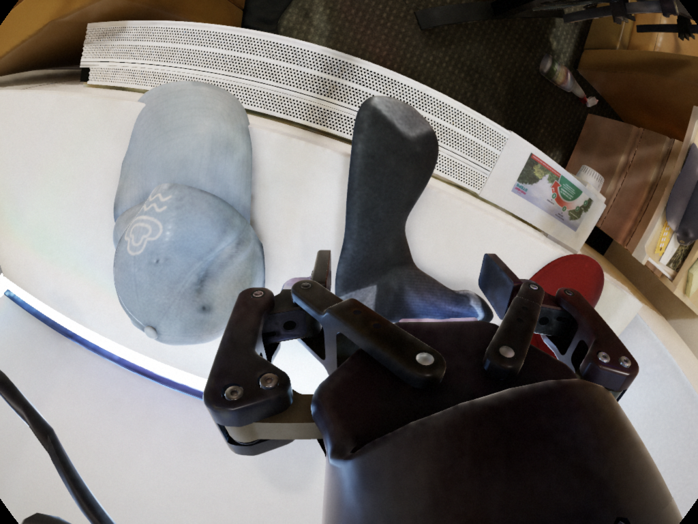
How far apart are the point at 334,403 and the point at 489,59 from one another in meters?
1.153

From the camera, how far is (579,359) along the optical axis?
0.302 ft

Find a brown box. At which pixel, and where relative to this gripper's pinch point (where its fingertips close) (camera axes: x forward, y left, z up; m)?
(657, 156), offset (0.298, -0.885, 0.310)

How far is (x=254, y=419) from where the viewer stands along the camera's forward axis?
0.064 m

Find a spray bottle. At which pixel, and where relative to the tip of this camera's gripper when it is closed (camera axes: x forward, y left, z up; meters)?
(553, 74), offset (0.560, -0.729, 0.693)

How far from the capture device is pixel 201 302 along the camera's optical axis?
238 millimetres

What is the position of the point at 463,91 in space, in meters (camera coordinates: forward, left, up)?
(0.848, -0.403, 0.603)

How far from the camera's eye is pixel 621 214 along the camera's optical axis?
615mm

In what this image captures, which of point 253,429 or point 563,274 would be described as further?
point 563,274

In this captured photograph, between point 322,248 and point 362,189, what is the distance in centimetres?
9.3

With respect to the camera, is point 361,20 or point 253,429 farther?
point 361,20

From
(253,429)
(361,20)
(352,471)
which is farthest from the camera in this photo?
(361,20)

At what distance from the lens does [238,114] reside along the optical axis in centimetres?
21.1

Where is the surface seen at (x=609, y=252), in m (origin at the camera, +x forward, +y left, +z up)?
(1.058, -1.321, 0.050)

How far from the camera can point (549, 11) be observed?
1.885ft

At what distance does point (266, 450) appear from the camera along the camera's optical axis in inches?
2.84

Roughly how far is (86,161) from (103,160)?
33 mm

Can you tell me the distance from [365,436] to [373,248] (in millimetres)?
197

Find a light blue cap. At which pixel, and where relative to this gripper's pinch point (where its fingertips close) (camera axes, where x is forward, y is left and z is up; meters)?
[171,238], offset (0.035, 0.178, 0.016)

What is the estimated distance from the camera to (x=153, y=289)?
0.709 ft
